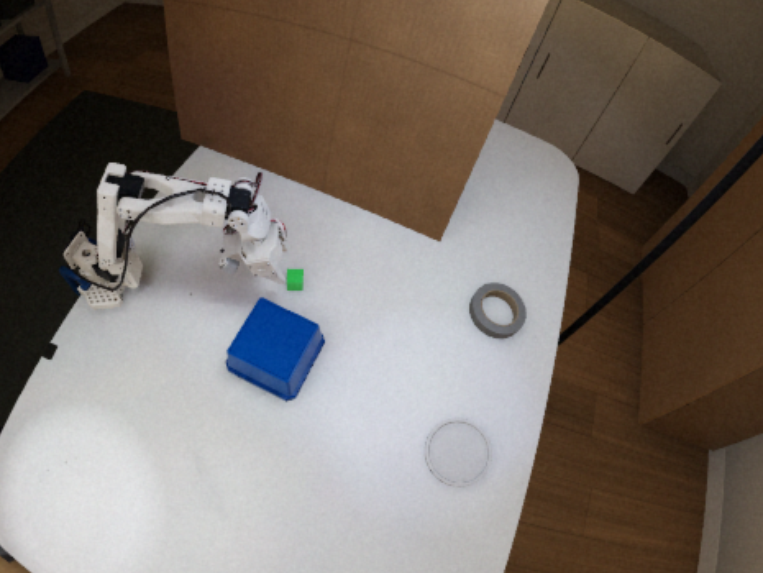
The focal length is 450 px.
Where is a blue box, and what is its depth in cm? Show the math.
Pixel: (273, 343)
Endpoints: (256, 386), (293, 312)
Size in the image = √((293 − 256)² + (386 − 312)²) = 83 px
Real size ≈ 11.5 cm
Depth = focal length × real size / size in the image = 450 × 11.5 / 83 = 62.3 cm
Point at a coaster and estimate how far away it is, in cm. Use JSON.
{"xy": [471, 457], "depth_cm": 60.6}
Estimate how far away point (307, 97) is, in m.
0.613
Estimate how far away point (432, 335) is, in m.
0.687
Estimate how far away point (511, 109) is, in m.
1.968
